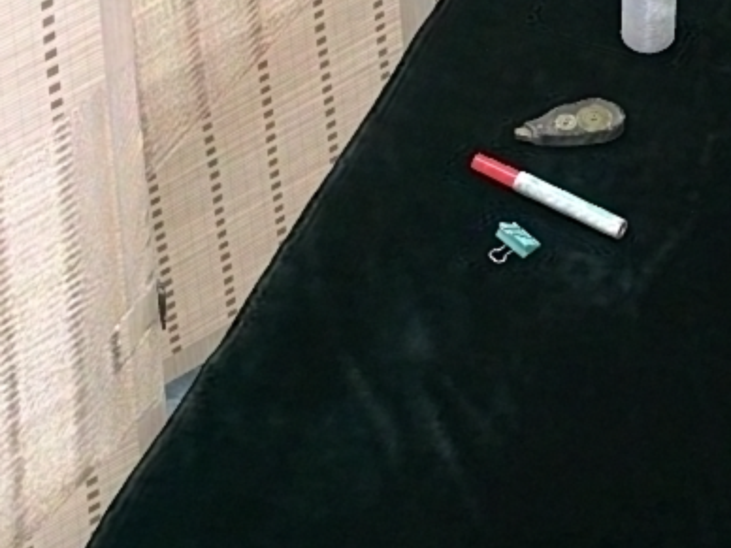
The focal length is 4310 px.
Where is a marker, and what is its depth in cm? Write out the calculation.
Pixel: (600, 215)
Endpoints: (515, 179), (625, 231)
Size in pixels = sqrt((625 - 515)^2 + (231 - 179)^2) = 122 px
Actual size: about 10.3 cm
Depth = focal length * actual size / size in pixels = 4310 * 10.3 / 122 = 363.9 cm
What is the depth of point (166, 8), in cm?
401.1
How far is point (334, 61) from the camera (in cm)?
422.1
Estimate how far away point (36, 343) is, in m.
3.36
